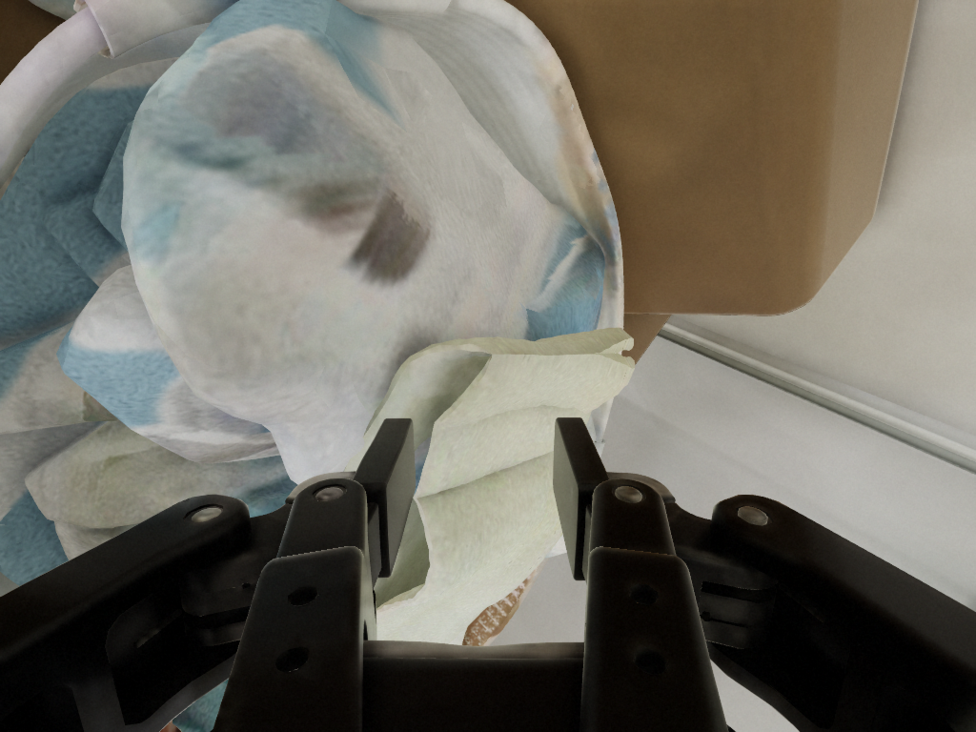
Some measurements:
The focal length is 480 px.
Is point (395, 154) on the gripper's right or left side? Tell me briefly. Point (395, 154) lies to the gripper's left.
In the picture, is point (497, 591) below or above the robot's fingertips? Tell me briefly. In the picture, point (497, 591) is below the robot's fingertips.
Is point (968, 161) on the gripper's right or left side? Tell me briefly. Point (968, 161) lies to the gripper's right.
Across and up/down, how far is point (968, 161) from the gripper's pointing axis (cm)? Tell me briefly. It's 34.9 cm to the right and 10.6 cm up.
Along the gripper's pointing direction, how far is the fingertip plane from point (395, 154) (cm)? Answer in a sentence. Along the gripper's pointing direction, point (395, 154) lies ahead of the fingertips by 3.9 cm.
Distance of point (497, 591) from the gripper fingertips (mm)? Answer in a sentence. The straight-line distance between the gripper tips and point (497, 591) is 151 mm.
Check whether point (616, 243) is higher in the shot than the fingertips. Yes.
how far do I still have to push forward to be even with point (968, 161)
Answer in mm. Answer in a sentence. The approach-axis offset between the TCP and point (968, 161) is 256 mm.
